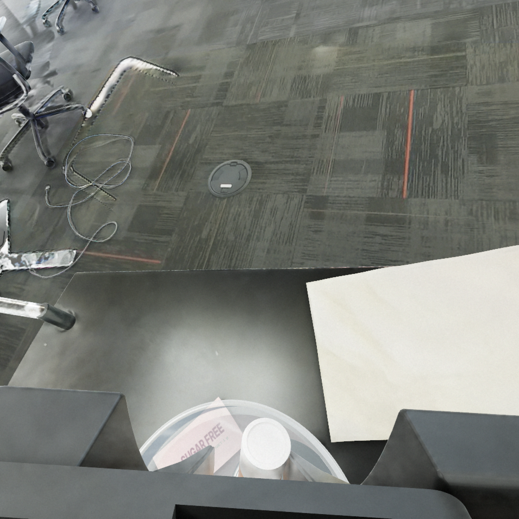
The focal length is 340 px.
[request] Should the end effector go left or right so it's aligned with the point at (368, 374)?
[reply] Confirmed: right.
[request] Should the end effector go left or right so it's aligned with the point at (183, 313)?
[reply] Confirmed: left.
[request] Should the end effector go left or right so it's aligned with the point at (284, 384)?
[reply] Confirmed: right.
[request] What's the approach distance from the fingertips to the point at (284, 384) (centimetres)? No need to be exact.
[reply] Still 9 cm.
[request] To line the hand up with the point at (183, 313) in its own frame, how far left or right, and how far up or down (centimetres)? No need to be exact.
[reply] It's 6 cm left and 2 cm down.
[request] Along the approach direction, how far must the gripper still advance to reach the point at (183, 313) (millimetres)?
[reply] The point at (183, 313) is 147 mm ahead.
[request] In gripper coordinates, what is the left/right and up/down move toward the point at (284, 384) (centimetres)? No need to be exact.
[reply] Shift 2 cm right and 4 cm down.
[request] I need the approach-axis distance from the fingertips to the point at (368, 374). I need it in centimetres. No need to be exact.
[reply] About 8 cm.
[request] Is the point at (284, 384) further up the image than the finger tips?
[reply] Yes.
